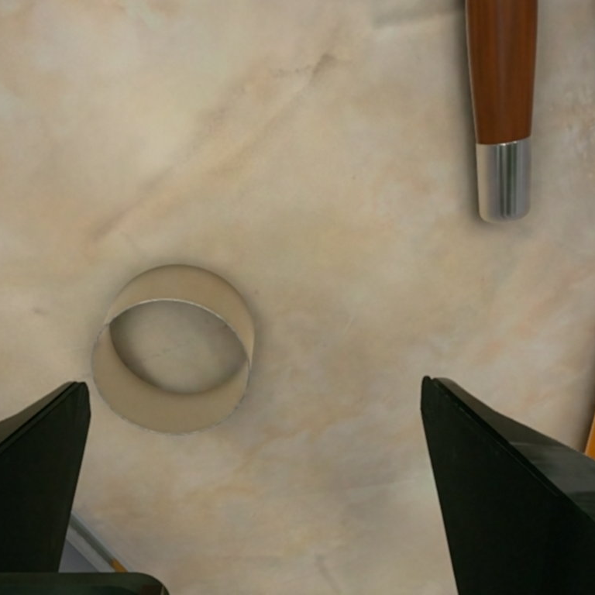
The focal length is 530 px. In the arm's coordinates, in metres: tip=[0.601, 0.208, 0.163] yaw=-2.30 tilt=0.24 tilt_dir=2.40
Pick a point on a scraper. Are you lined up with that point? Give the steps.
Scraper: pixel (498, 87)
Where the gripper would land: (253, 290)
Offset right in the picture ≈ 0.089 m
Offset up in the picture ≈ 0.088 m
Picture right, in the arm's axes = (cos(yaw), sin(yaw)) = (cos(-2.30), sin(-2.30)) = (-0.666, -0.746)
Picture up, in the arm's axes = (-sin(yaw), cos(yaw)) = (0.746, -0.666)
Move = offset right × picture right + offset up × picture up = 0.089 × (-0.666, -0.746) + 0.088 × (0.746, -0.666) = (0.006, -0.125) m
Target = tip + move = (0.601, 0.208) + (0.006, -0.125) = (0.607, 0.083) m
Distance to move = √(0.006² + (-0.125)²) = 0.125 m
Lined up (within 0.02 m)? 0.125 ≥ 0.02, so no
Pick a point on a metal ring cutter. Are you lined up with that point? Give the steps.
Metal ring cutter: pixel (128, 404)
Where the gripper would land: (253, 290)
Offset right in the picture ≈ -0.057 m
Offset up in the picture ≈ -0.046 m
Picture right, in the arm's axes = (cos(yaw), sin(yaw)) = (cos(-2.30), sin(-2.30)) = (-0.666, -0.746)
Picture up, in the arm's axes = (-sin(yaw), cos(yaw)) = (0.746, -0.666)
Move = offset right × picture right + offset up × picture up = -0.057 × (-0.666, -0.746) + (-0.046) × (0.746, -0.666) = (0.004, 0.073) m
Target = tip + move = (0.601, 0.208) + (0.004, 0.073) = (0.605, 0.281) m
Distance to move = √(0.004² + 0.073²) = 0.073 m
Lined up (within 0.02 m)? 0.073 ≥ 0.02, so no
